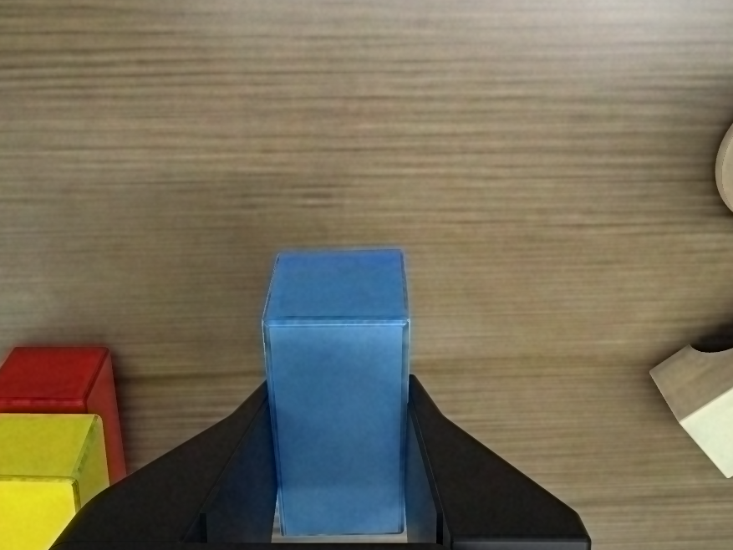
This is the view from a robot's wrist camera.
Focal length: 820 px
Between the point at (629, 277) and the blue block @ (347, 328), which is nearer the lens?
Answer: blue block @ (347, 328)
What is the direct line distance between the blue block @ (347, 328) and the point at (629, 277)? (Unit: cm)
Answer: 12.2
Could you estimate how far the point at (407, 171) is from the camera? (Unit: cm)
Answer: 23.4
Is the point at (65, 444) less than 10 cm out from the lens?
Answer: No
